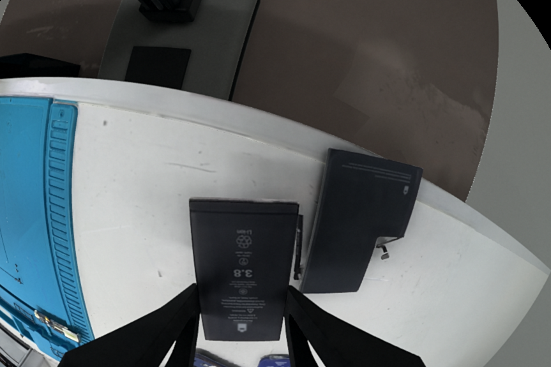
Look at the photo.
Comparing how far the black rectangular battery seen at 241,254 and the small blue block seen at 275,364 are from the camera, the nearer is the black rectangular battery.
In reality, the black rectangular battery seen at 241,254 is 0.049 m wide.
